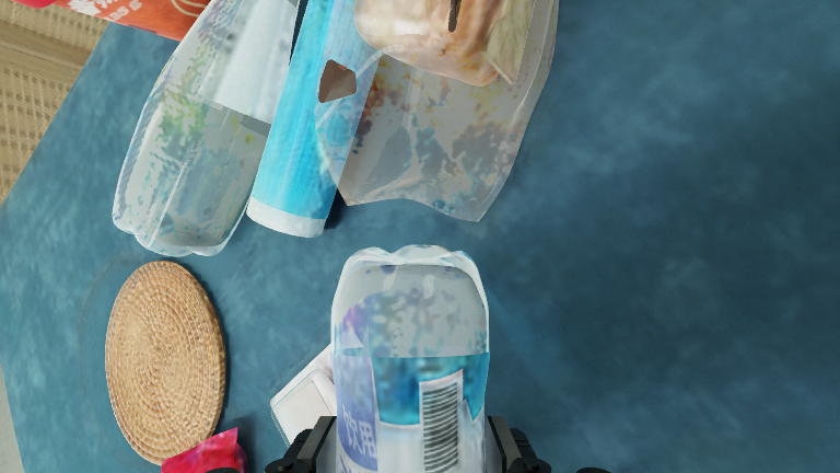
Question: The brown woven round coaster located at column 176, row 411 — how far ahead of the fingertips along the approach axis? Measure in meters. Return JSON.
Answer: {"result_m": 0.157}

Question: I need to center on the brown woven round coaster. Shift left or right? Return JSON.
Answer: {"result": "left"}

